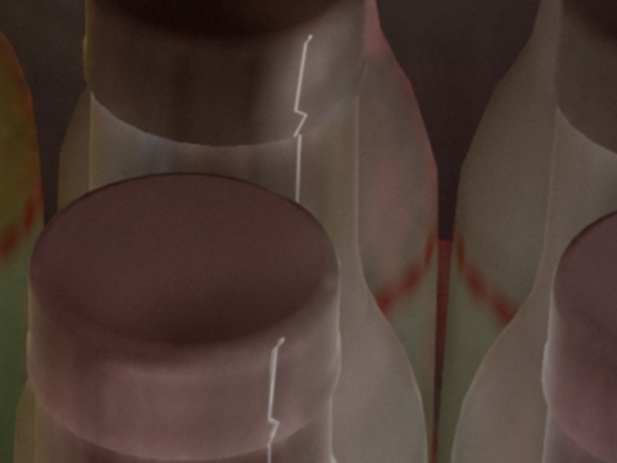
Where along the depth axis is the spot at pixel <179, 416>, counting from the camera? Around 0.506 m
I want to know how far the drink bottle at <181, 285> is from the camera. Around 0.511 m
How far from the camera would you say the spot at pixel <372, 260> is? Around 0.656 m
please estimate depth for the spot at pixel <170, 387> Around 0.503 m
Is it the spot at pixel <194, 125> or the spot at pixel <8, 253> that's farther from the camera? The spot at pixel <8, 253>
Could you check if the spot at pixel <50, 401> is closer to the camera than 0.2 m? No
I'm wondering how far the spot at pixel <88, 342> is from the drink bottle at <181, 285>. Around 0.015 m
